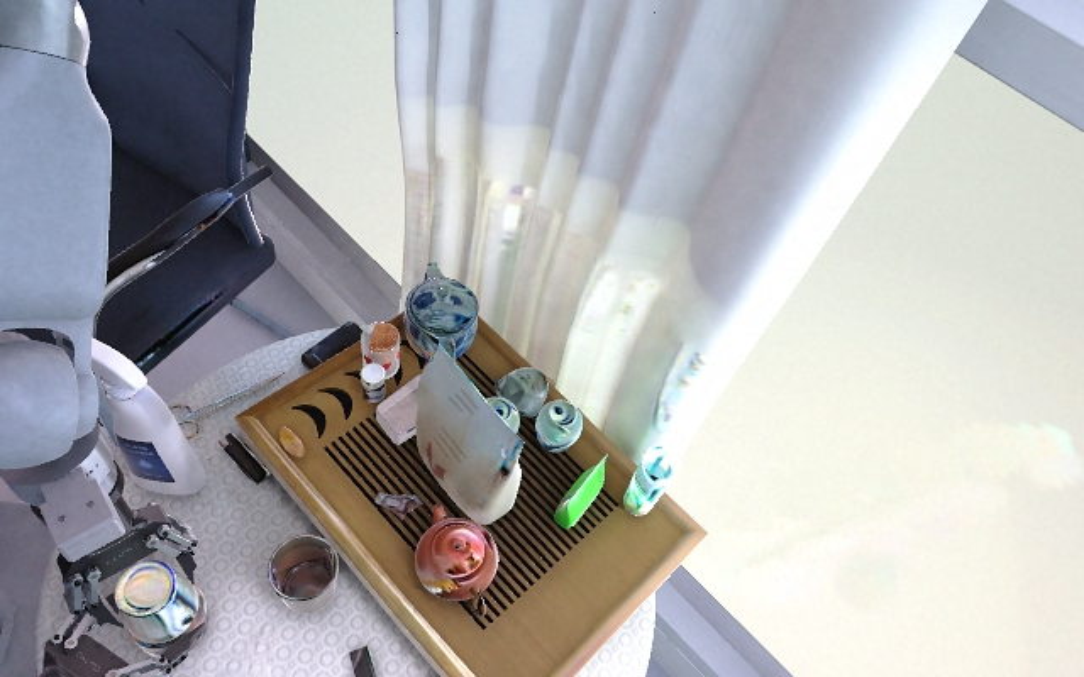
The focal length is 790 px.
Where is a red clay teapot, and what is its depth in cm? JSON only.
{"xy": [485, 574], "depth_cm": 82.6}
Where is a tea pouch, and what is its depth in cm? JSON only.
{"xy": [446, 403], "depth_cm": 82.0}
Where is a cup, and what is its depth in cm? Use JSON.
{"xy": [302, 586], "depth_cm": 88.6}
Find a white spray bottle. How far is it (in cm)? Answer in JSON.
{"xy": [153, 444], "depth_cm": 82.5}
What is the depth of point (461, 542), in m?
0.811
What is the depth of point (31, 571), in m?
1.203
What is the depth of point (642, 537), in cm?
92.1
